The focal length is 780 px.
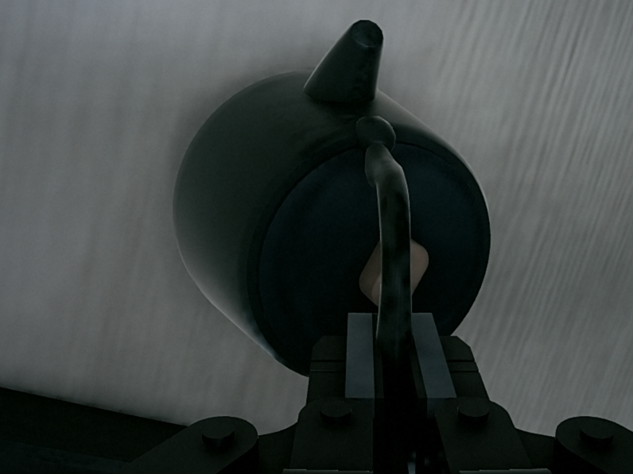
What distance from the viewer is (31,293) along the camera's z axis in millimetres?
272

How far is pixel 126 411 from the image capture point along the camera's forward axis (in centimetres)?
29.8

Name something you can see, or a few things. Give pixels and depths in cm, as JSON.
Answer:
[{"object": "black teapot", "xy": [210, 187], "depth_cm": 22.9}]

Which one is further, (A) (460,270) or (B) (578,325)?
(B) (578,325)

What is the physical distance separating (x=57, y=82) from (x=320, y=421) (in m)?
0.173

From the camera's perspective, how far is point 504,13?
29.5cm

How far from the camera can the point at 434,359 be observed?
5.67 inches

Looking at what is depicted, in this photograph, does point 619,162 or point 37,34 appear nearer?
point 37,34

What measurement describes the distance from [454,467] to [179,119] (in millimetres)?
186

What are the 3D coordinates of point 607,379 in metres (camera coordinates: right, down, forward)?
(0.141, 0.069, 0.375)

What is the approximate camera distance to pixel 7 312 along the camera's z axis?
0.271 metres

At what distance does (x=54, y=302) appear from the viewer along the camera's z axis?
0.275m

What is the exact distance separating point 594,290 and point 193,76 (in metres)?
0.206

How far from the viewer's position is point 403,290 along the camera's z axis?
143 mm

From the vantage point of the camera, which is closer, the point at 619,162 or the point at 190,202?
the point at 190,202

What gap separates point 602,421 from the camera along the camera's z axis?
12.2cm

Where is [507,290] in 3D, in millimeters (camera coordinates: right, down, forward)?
(83, 24, 338)

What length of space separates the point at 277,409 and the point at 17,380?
0.328ft
